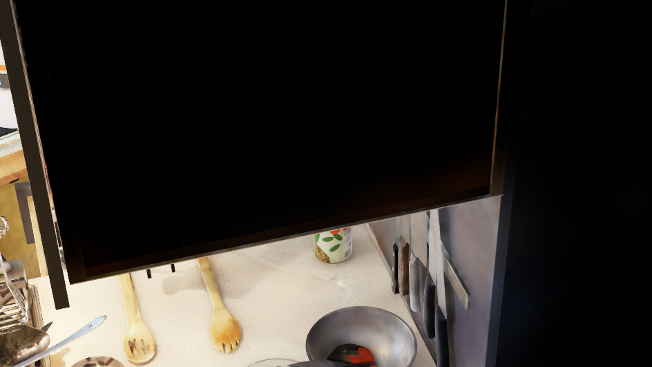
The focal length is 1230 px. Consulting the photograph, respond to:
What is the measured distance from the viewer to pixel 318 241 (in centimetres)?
239.7

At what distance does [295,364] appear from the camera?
2066 mm

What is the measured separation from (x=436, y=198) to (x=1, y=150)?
1.36 m

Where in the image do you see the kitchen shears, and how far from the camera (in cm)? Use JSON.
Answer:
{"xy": [332, 363], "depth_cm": 212.1}

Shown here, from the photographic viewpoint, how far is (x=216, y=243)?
1626 millimetres

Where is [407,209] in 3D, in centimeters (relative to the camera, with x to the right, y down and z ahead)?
(11.1, 3.5, 168.9)

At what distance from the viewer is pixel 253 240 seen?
164.2 cm

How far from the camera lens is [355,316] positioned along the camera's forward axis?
7.263 ft

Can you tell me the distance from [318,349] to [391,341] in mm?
134

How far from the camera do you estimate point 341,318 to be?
2209 millimetres

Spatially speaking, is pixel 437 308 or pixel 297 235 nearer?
pixel 297 235

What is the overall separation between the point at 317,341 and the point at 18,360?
0.52 metres

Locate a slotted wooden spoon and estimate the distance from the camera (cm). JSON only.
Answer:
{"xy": [135, 319], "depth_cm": 228.9}

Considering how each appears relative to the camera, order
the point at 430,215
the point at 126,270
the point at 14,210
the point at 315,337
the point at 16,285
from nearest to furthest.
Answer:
1. the point at 126,270
2. the point at 430,215
3. the point at 315,337
4. the point at 16,285
5. the point at 14,210

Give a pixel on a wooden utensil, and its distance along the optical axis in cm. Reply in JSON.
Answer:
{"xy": [224, 332], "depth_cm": 226.3}

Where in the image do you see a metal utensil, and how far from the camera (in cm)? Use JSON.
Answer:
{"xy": [14, 291], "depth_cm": 170.7}

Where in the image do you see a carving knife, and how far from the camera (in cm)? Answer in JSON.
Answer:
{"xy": [432, 276], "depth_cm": 208.5}

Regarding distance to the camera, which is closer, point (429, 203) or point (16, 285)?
point (429, 203)

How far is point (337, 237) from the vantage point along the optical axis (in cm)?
237.5

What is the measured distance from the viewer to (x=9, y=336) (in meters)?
2.15

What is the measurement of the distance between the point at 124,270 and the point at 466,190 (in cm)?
47.7

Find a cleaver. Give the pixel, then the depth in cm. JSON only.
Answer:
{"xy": [417, 220], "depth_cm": 209.8}

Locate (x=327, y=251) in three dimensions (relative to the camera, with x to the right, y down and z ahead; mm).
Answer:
(3, 131, 2397)
